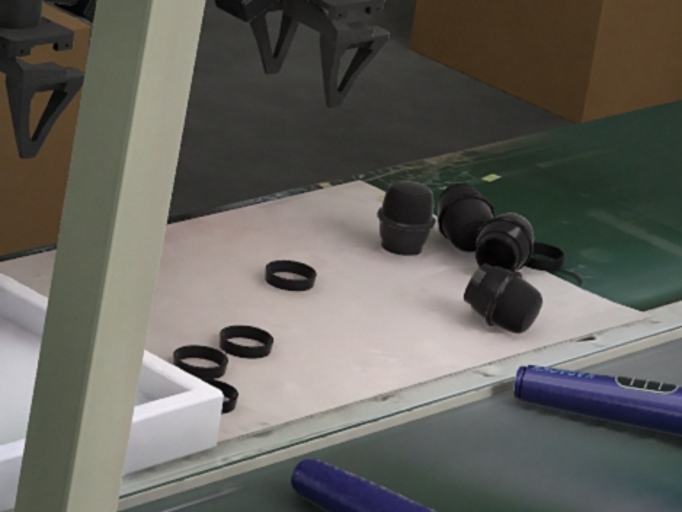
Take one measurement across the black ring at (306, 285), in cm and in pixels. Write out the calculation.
Physical size ~ 4.6 cm
Opposite edges: (264, 275), (316, 275)
Apparent size = 316 - 264 = 52 px
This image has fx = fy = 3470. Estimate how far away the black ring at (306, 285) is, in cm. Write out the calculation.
Distance = focal length * physical size / apparent size = 3470 * 4.6 / 52 = 307.0 cm
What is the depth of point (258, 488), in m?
2.60
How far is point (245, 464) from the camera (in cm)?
261.5
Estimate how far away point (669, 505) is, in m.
2.68
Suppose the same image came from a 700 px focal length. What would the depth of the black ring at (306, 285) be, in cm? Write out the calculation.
Distance = focal length * physical size / apparent size = 700 * 4.6 / 52 = 61.9 cm
